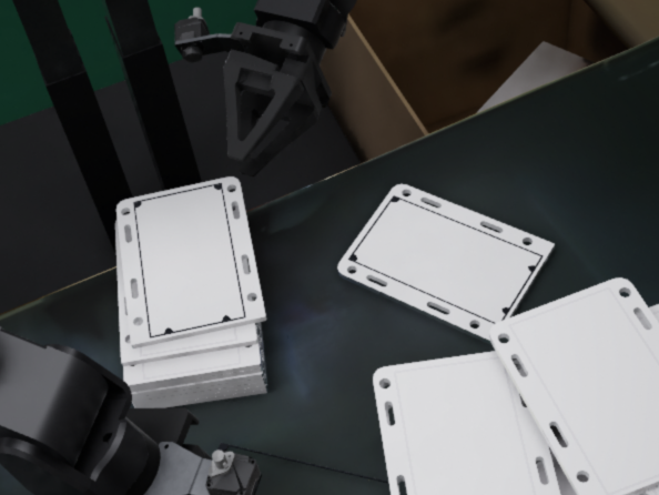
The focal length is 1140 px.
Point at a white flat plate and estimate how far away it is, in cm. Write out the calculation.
Position in the image: (201, 293)
Opposite edges: (123, 274), (252, 248)
Apparent size = √((252 − 123)² + (274 − 248)²) = 132 px
Real size ≈ 10.5 cm
Depth = focal length × real size / apparent size = 1140 × 10.5 / 132 = 90.7 cm
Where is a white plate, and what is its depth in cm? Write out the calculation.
Position in the image: (412, 239)
Opposite edges: (366, 224), (524, 295)
Apparent size = √((524 − 366)² + (295 − 224)²) = 173 px
Real size ≈ 14.4 cm
Depth = focal length × real size / apparent size = 1140 × 14.4 / 173 = 94.9 cm
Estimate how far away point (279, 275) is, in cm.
94.3
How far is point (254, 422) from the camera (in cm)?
87.1
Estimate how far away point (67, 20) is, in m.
2.280
